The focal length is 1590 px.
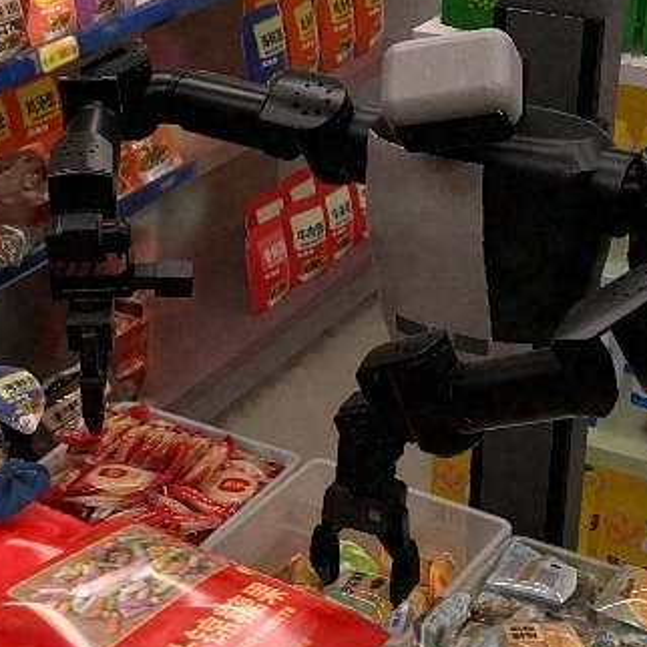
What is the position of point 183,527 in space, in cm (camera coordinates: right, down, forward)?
(-17.5, 25.5, 198.3)

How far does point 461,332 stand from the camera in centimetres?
195.5

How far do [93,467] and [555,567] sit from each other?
61.6 centimetres

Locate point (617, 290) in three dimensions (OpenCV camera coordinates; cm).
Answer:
(29.1, -3.3, 157.7)

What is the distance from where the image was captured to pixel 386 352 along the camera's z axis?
1711 mm

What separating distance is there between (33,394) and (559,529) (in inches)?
51.14

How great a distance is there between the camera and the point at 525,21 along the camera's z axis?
2.013 meters

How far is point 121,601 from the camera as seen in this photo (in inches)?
67.55

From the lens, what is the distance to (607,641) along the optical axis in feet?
5.690

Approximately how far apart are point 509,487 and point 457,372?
672 millimetres

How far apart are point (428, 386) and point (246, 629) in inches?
12.75

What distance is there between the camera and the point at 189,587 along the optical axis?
1.749m

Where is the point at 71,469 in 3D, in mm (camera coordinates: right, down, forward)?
(-334, 193, 2101)

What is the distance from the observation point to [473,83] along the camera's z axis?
5.756 ft

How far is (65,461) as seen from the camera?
2119 mm

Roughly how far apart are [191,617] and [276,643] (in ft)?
0.322

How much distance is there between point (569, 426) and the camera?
2.238 m

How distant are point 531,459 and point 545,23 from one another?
2.078 ft
